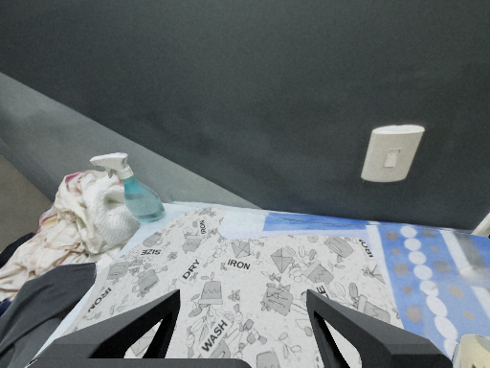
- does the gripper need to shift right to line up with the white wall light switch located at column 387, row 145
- Yes.
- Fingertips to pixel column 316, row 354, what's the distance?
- 26.6 centimetres.
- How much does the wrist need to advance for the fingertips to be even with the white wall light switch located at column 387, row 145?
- 23.4 centimetres.
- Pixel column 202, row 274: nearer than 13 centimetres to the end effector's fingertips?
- No.
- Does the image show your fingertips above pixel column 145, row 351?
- Yes.
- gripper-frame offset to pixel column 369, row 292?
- 22.6 centimetres right, then 13.8 centimetres down, then 20.1 centimetres forward.
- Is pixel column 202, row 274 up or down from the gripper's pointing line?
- Down.
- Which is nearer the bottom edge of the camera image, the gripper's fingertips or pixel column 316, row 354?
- Pixel column 316, row 354.
